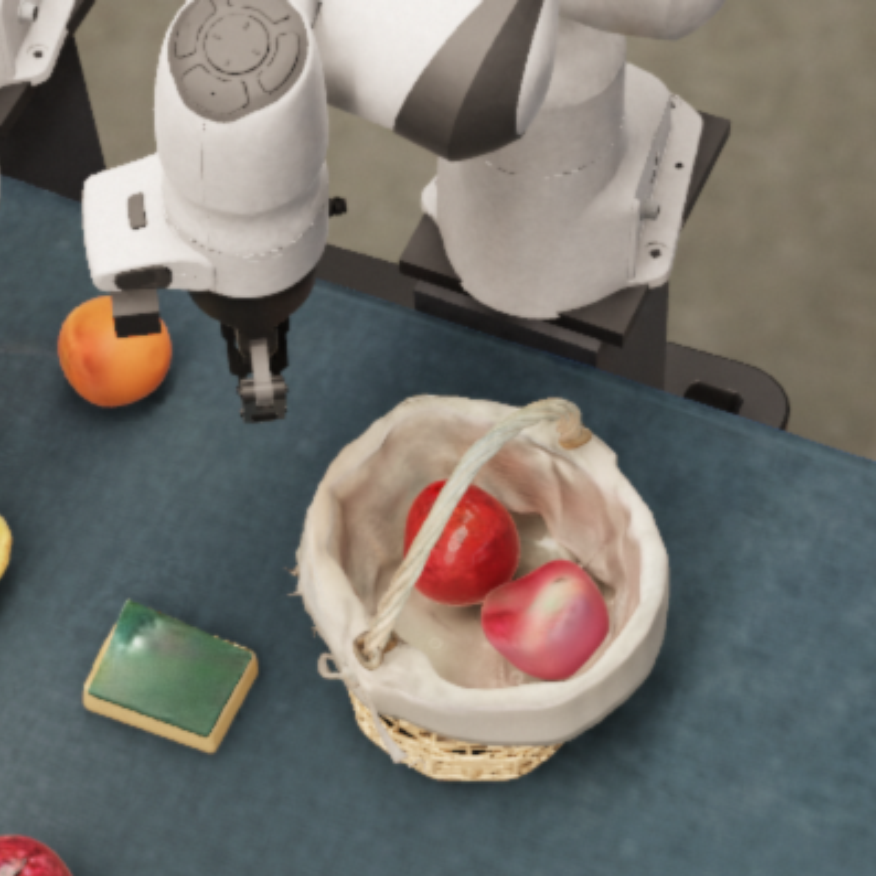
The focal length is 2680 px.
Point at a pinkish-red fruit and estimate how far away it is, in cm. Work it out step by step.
Position in the image: (528, 627)
Edge pixels: (505, 659), (589, 575)
Size in pixels = √((589 - 505)² + (659 - 575)²) = 119 px
Actual size ≈ 7.4 cm
Distance from the camera = focal length × actual size / size in pixels = 2680 × 7.4 / 119 = 166.7 cm
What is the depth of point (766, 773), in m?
1.677
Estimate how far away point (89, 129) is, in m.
2.199
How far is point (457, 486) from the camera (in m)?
1.559
